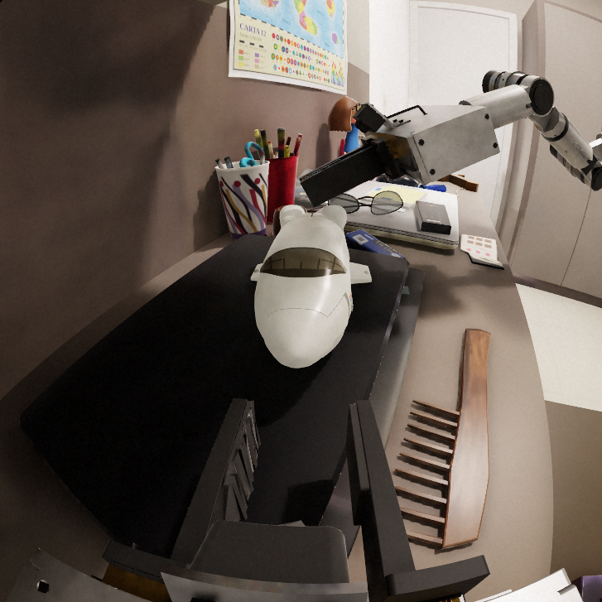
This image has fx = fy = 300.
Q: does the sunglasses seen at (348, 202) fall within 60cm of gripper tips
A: Yes
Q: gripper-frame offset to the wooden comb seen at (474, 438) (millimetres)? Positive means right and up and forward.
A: [115, -50, 29]
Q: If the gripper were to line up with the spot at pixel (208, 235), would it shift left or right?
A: left
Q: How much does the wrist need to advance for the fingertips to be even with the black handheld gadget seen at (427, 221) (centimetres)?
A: 35.1
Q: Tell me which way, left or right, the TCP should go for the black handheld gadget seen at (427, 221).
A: right
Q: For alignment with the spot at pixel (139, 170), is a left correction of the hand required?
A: Yes
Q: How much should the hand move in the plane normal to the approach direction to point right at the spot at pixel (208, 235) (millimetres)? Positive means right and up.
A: [-170, 41]
